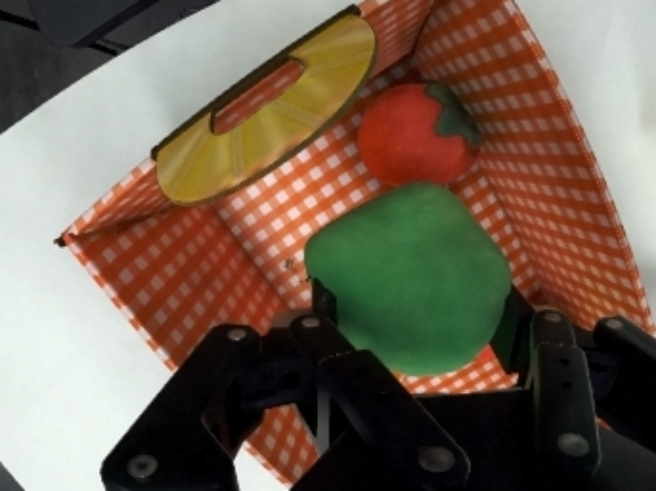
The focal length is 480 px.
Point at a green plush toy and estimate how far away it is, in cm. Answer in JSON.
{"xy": [421, 298], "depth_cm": 13.2}
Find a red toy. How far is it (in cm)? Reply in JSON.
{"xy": [410, 136], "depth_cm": 19.3}
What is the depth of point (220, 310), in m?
0.21
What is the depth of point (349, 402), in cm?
8.6
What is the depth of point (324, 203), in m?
0.24
